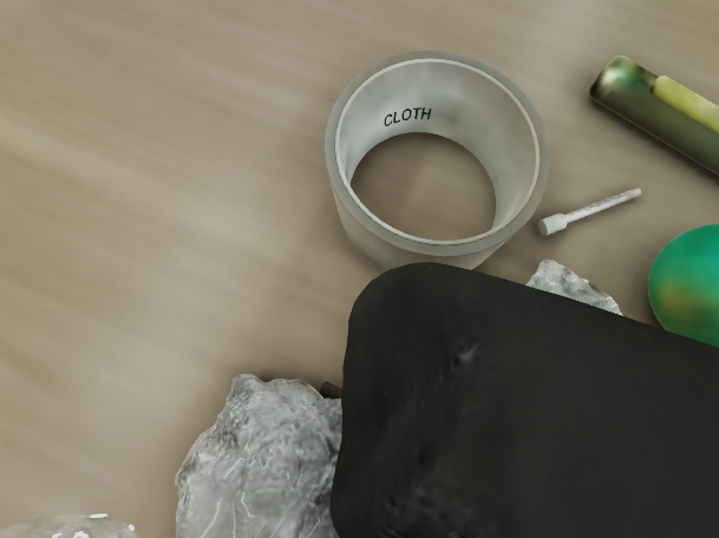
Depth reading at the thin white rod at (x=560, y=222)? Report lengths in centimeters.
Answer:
17.1
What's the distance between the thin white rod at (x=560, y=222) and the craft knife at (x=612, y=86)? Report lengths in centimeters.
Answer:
7.4
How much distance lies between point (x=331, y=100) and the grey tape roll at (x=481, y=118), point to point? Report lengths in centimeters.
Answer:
8.3
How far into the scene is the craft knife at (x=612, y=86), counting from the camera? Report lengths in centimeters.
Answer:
17.5
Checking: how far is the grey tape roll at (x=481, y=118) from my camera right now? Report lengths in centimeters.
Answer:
16.5
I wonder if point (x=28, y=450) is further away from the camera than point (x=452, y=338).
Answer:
yes
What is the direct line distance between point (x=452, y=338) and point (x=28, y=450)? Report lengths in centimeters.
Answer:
20.1
